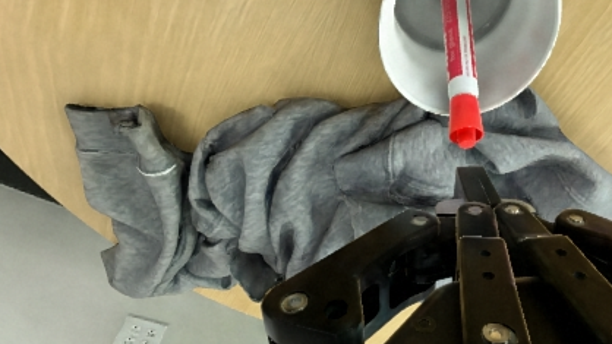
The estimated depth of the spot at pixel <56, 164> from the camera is 438 mm.
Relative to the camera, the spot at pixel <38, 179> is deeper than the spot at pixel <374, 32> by 164 mm.
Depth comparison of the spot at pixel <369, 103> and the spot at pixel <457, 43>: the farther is the spot at pixel <369, 103>.
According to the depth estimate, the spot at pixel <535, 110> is 252 mm from the camera.
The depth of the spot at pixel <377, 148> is 285 mm.
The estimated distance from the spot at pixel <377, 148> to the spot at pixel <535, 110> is 119 mm.
